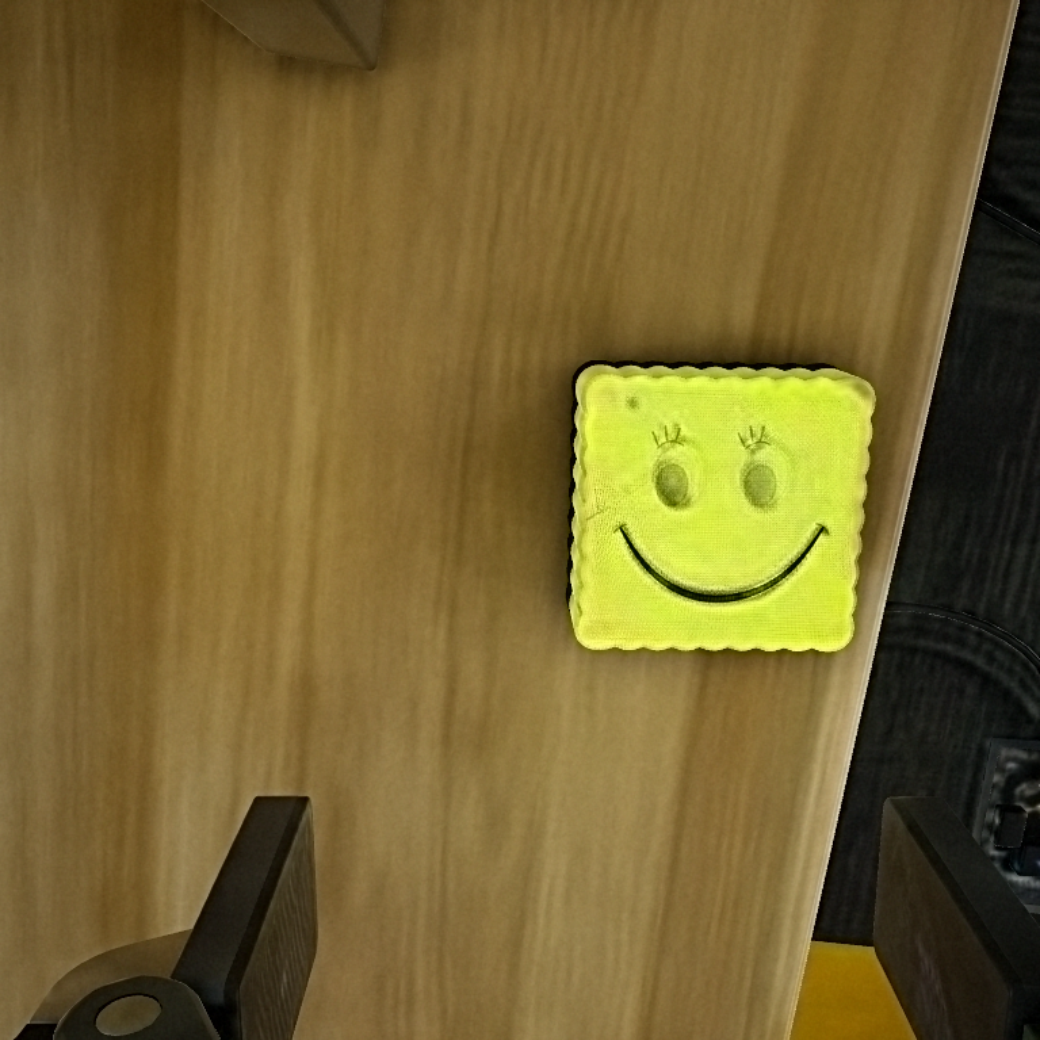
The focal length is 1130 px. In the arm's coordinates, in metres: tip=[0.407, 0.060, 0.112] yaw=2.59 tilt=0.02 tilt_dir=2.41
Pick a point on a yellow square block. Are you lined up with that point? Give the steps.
Yellow square block: pixel (662, 539)
Spot straight below the gripper: (558, 631)
Gap right in the picture ≈ 0.017 m
Gap up in the picture ≈ 0.024 m
Picture right, in the arm's axes = (cos(yaw), sin(yaw)) = (cos(2.59), sin(2.59)) = (-0.852, 0.524)
Picture up, in the arm's axes = (-sin(yaw), cos(yaw)) = (-0.524, -0.852)
Move = gap right * picture right + gap up * picture up = 0.017 * (-0.852, 0.524) + 0.024 * (-0.524, -0.852) = (-0.027, -0.012) m
Target = tip + move = (0.407, 0.060) + (-0.027, -0.012) = (0.380, 0.048) m
Distance to move = sqrt((-0.027)^2 + (-0.012)^2) = 0.030 m
Lined up (within 0.02 m)? 0.030 >= 0.02, so no
